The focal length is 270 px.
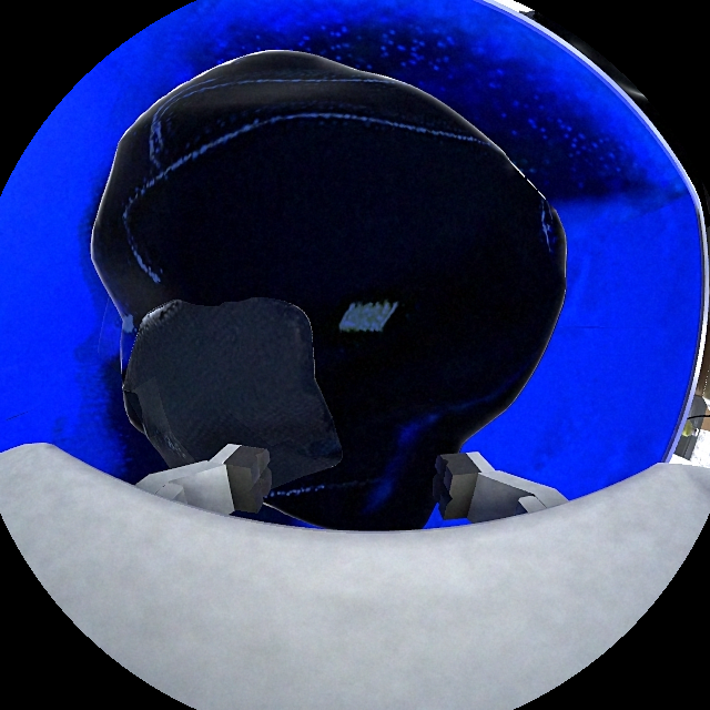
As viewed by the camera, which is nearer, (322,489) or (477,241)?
(477,241)

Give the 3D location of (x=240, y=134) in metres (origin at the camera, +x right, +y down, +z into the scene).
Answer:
(-0.043, -0.083, 0.070)

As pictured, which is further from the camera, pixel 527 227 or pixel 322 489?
pixel 322 489

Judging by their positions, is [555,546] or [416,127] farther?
[416,127]

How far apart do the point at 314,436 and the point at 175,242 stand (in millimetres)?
130

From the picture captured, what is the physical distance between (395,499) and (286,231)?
21.4cm

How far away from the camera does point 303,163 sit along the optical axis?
8.1 centimetres

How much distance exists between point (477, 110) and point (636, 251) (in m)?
0.146

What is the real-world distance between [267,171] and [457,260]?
9.4 cm

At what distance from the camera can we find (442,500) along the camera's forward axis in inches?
2.92

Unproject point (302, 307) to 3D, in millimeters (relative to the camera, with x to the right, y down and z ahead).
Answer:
(-26, -24, 131)

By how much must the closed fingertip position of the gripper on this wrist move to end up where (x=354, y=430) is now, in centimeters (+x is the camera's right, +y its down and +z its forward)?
(0.1, 1.6, 10.6)

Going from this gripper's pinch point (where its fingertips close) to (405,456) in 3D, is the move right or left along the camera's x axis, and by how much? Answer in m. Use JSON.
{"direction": "right", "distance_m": 0.042}

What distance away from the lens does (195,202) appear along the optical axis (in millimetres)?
88

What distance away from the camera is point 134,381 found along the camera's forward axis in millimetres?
149

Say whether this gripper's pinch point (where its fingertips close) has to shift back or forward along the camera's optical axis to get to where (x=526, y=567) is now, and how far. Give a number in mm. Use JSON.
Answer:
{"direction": "back", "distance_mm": 65}

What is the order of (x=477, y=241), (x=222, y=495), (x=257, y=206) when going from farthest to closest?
1. (x=477, y=241)
2. (x=257, y=206)
3. (x=222, y=495)

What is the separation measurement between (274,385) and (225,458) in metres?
0.051

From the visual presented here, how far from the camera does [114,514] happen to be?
2.7 centimetres

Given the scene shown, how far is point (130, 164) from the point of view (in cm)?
8.4

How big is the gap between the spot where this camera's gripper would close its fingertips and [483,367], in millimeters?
102

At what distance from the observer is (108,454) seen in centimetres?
15.6

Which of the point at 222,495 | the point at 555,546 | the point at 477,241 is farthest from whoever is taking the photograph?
the point at 477,241

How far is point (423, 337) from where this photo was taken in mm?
143

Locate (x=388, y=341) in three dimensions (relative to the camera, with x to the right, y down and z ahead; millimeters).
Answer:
(19, -8, 147)

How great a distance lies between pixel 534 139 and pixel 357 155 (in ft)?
0.427

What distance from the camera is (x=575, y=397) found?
0.140 m
